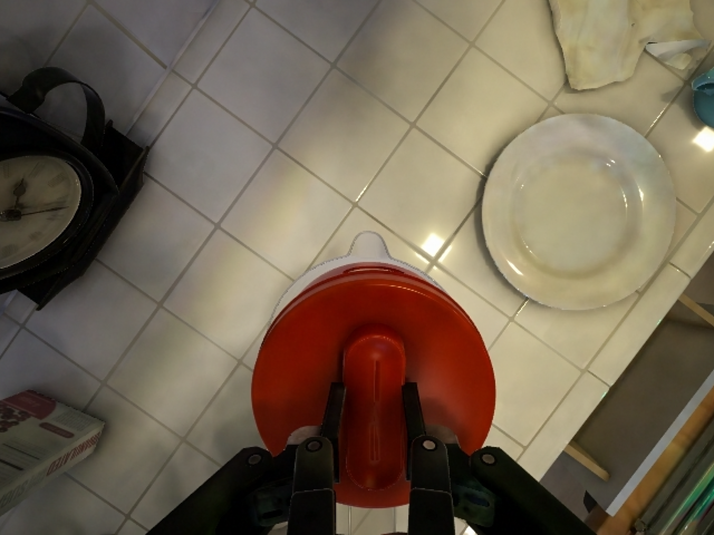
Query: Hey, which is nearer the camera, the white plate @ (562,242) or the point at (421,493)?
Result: the point at (421,493)
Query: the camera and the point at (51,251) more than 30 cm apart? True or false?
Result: true
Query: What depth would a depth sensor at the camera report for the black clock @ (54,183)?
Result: about 33.9 cm
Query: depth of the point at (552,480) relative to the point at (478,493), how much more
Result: about 122.6 cm
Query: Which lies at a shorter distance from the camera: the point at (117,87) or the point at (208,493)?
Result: the point at (208,493)
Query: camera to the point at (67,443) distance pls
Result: about 39.8 cm
